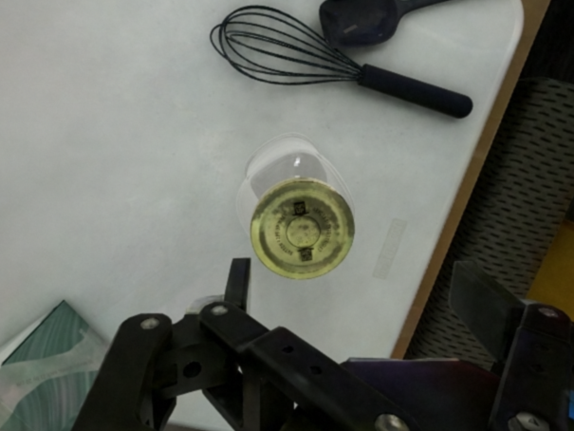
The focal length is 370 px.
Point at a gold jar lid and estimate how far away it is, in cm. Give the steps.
Position in the image: (284, 240)
Opposite edges: (250, 228), (354, 228)
Apparent span = 354 - 250 = 104 px
Physical span: about 6.5 cm
Depth = focal length * physical span / apparent span = 370 * 6.5 / 104 = 23.1 cm
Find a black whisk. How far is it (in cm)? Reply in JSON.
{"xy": [373, 79], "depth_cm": 35.4}
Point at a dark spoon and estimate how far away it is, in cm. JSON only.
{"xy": [344, 11], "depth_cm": 35.2}
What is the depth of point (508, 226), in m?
0.488
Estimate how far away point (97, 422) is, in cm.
7.1
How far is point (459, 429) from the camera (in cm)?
7.4
